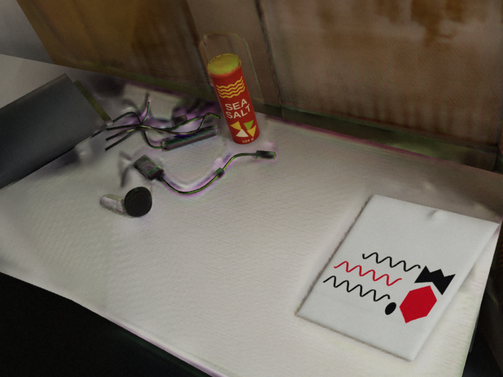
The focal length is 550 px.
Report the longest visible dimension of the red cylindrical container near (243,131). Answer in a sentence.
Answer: It comes to about 0.21 m.
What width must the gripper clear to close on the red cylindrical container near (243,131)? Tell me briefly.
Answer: Best guess: 0.07 m.
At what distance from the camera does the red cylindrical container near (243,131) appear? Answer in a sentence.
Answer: It's roughly 1.24 m from the lens.
